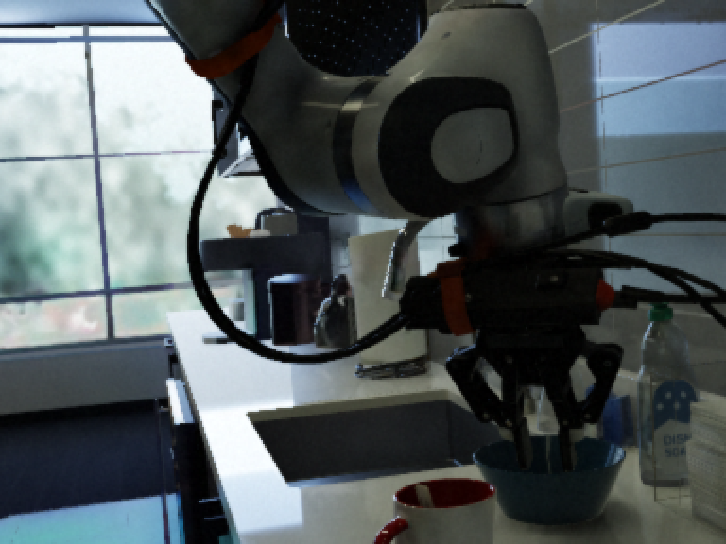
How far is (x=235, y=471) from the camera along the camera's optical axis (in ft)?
4.352

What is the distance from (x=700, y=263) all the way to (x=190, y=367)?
5.131ft

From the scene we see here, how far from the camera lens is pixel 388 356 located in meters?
2.013

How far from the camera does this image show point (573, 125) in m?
1.458

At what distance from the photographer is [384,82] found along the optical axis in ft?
1.860

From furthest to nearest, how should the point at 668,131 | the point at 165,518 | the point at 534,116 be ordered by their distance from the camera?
the point at 165,518
the point at 668,131
the point at 534,116

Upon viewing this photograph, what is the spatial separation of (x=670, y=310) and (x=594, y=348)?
480mm

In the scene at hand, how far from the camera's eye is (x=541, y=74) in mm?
605

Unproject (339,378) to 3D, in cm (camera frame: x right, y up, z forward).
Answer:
(-5.4, -24.4, 206.7)

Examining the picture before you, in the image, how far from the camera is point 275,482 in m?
1.252

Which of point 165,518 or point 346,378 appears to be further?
point 165,518

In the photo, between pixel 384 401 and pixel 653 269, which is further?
pixel 384 401

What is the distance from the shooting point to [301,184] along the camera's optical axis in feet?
2.043

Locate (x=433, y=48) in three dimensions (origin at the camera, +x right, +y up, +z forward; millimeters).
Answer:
(46, 144, 580)

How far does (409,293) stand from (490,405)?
0.485 ft

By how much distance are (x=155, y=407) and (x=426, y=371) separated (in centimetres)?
86.0

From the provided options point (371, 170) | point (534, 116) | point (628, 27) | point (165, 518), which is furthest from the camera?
point (165, 518)

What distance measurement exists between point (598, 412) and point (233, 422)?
1.095 metres

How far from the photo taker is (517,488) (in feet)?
3.233

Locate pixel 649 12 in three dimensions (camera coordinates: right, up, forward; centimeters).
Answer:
(38.9, 35.3, 122.1)

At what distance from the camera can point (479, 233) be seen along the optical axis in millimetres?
632

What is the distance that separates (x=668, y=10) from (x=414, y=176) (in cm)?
78.6
